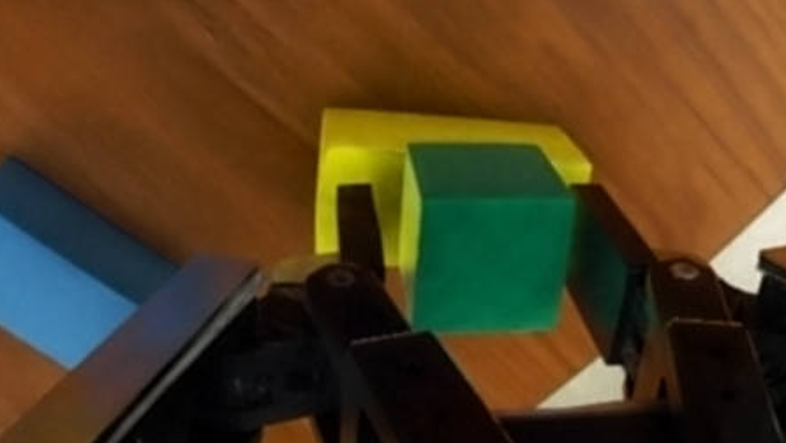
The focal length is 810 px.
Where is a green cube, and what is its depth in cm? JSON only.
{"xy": [492, 260], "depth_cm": 14.8}
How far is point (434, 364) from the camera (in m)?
0.094
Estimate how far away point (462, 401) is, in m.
0.087
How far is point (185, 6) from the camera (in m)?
0.191
